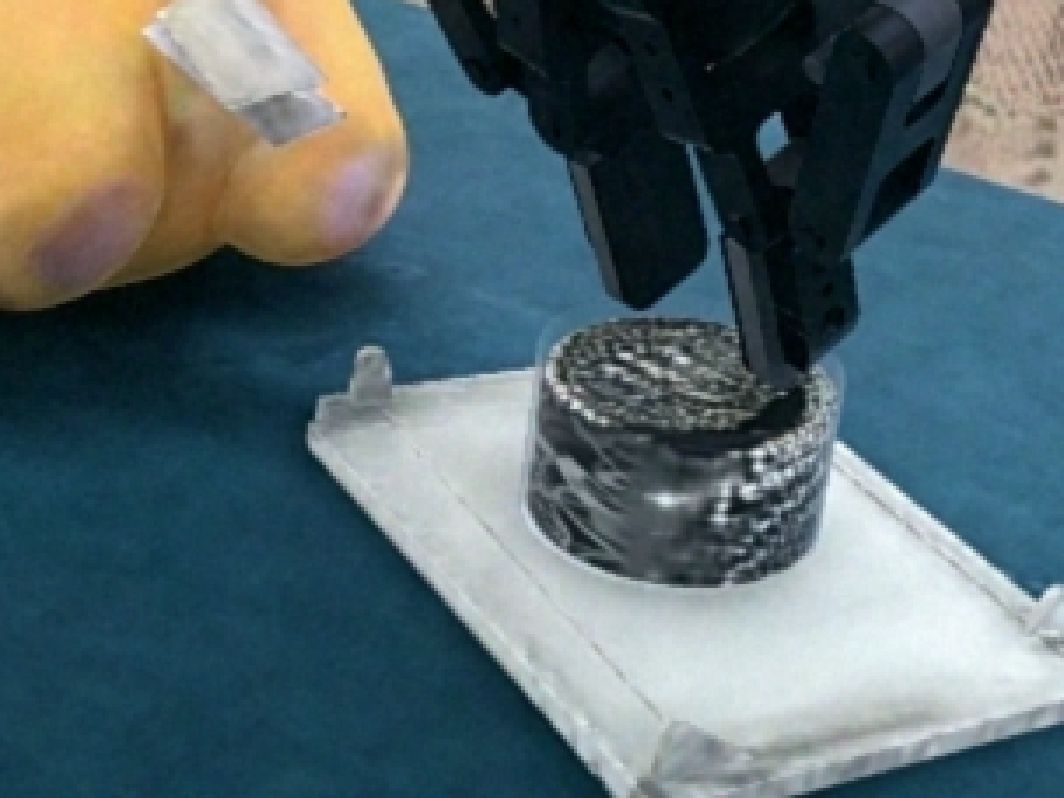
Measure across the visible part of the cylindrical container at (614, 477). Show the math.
True span ~ 5.6 cm
Edges: (528, 422), (829, 465)
Span in pixels = sqrt((829 - 528)**2 + (465 - 422)**2) = 304 px
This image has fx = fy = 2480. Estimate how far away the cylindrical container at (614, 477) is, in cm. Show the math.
Depth = focal length * true span / span in pixels = 2480 * 5.6 / 304 = 45.7 cm
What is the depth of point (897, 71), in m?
0.368
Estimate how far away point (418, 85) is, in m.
0.690
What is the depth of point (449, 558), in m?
0.451
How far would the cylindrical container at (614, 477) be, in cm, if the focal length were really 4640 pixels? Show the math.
Depth = focal length * true span / span in pixels = 4640 * 5.6 / 304 = 85.5 cm
